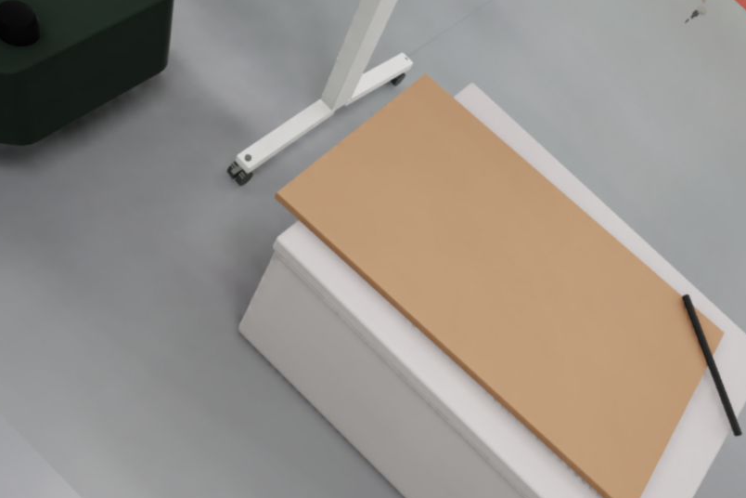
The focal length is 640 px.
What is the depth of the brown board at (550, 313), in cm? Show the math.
Actual size ≈ 73.2 cm
Endpoints: (352, 132), (676, 427)
Apparent size = √((676 - 352)² + (427 - 132)²) = 438 px
Distance = focal length · actual size / apparent size = 640 · 73.2 / 438 = 107.0 cm
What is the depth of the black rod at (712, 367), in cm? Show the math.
Actual size ≈ 25.8 cm
Endpoints: (685, 294), (738, 435)
Apparent size = √((738 - 685)² + (435 - 294)²) = 151 px
Distance = focal length · actual size / apparent size = 640 · 25.8 / 151 = 109.4 cm
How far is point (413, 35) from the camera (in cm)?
183.9
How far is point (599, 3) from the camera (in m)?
2.20
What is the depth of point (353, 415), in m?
1.21
